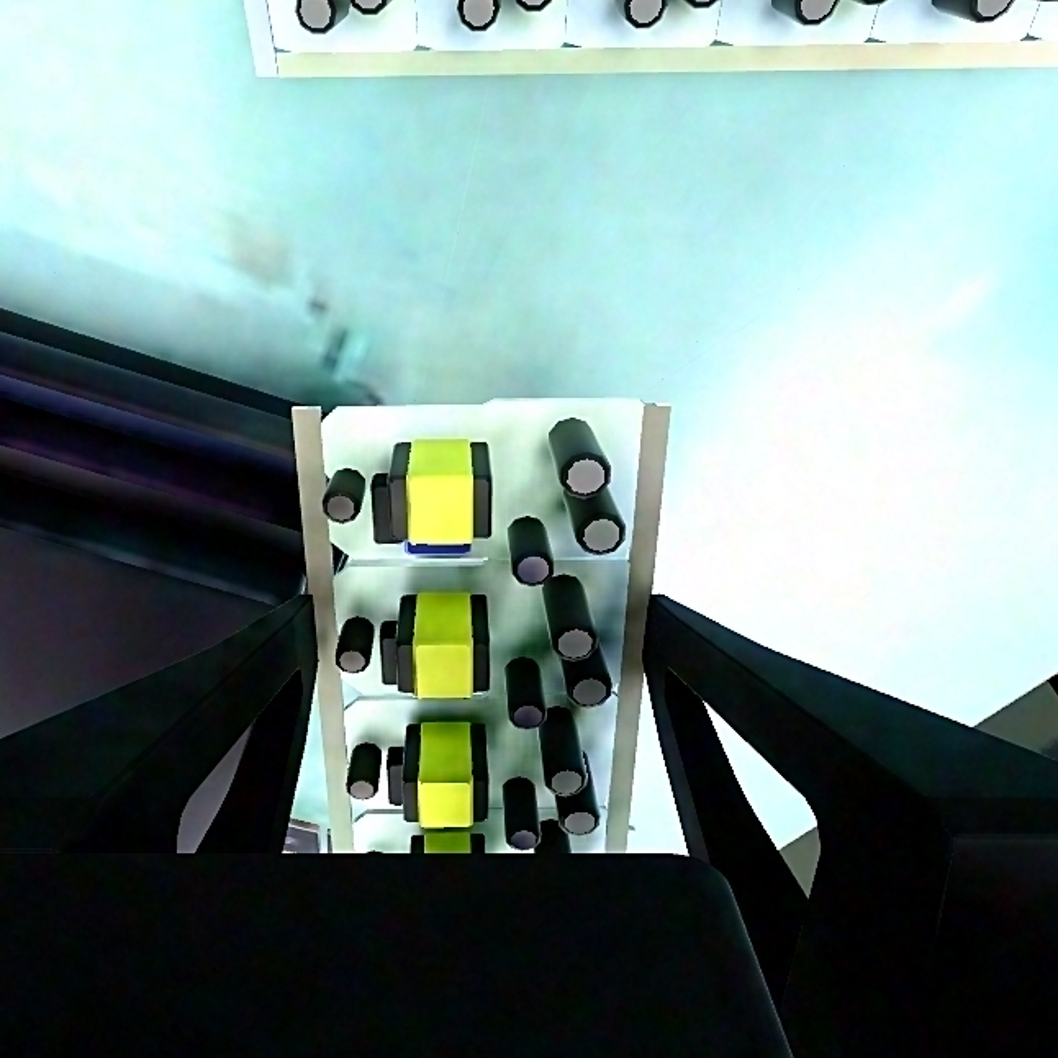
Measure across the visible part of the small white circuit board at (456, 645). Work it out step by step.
Physical size: about 5.4 cm
Endpoints: (336, 648), (623, 641)
Size in pixels = sqrt((623 - 336)^2 + (648 - 641)^2) = 287 px
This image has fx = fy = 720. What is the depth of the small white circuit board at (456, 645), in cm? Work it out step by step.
Depth = focal length * physical size / size in pixels = 720 * 5.4 / 287 = 13.5 cm
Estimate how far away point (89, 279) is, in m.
0.187
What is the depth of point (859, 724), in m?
0.074
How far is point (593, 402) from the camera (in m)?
0.119
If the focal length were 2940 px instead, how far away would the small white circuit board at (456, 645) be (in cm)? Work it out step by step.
Depth = focal length * physical size / size in pixels = 2940 * 5.4 / 287 = 55.3 cm
